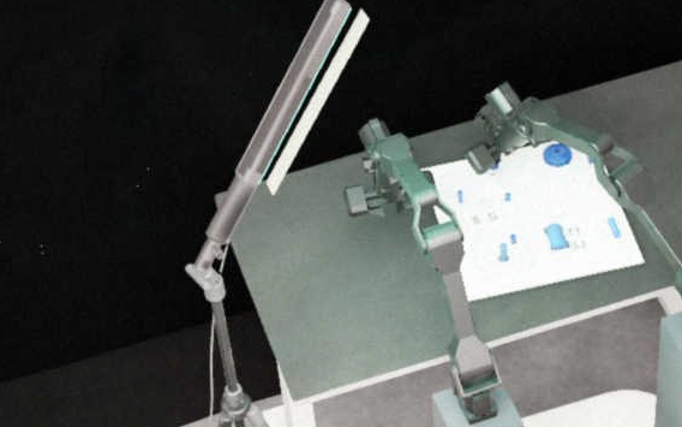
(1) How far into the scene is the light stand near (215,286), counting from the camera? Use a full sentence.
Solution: As far as I can tell, the light stand near (215,286) is 385 centimeters from the camera.
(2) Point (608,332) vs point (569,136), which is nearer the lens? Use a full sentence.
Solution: Comparing point (608,332) with point (569,136), the nearer to the camera is point (569,136).
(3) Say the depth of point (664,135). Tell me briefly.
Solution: The depth of point (664,135) is 464 centimeters.
